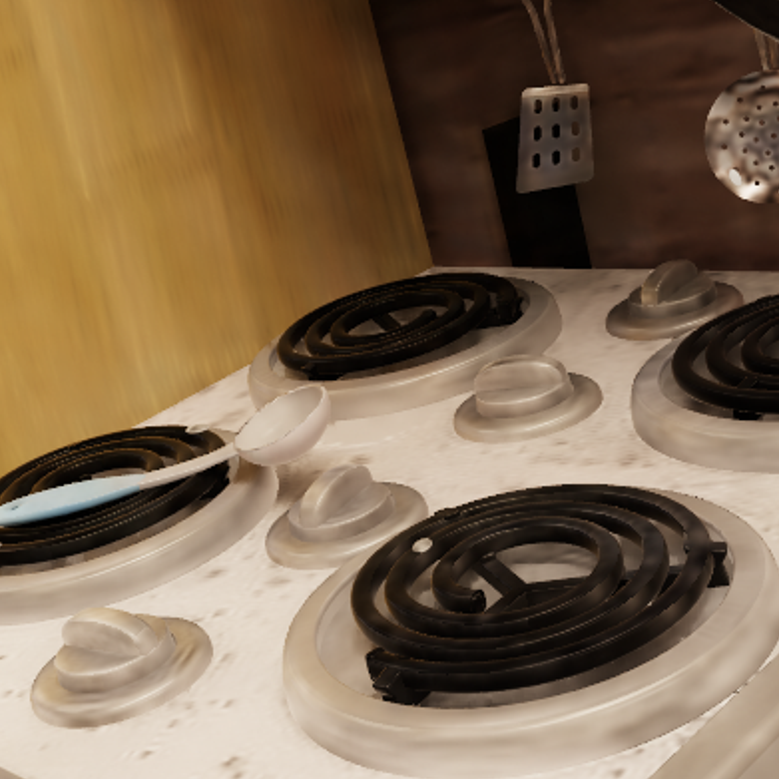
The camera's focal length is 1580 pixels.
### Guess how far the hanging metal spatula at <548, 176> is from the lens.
634 millimeters.

